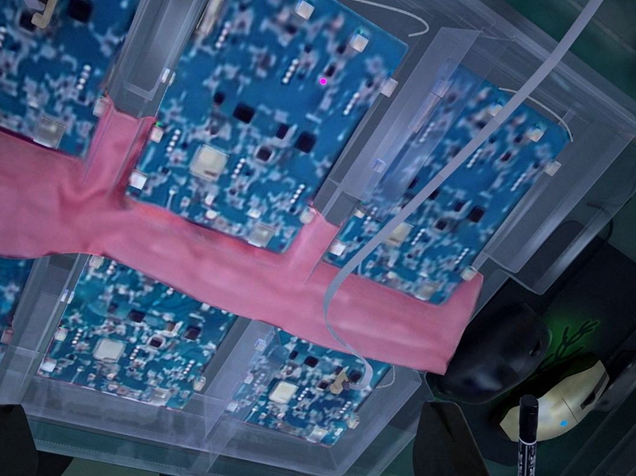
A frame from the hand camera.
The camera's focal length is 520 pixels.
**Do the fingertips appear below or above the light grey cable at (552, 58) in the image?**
below

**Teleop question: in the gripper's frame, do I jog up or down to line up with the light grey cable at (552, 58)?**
up

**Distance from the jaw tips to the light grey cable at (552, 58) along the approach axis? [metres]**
0.171 m

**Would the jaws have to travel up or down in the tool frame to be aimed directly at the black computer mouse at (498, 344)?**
down

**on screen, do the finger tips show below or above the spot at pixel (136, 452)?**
above

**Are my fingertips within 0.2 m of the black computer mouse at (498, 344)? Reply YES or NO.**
NO

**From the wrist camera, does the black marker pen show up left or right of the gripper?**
right

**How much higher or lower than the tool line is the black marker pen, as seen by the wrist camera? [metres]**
down by 0.185 m

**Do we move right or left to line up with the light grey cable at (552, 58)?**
right

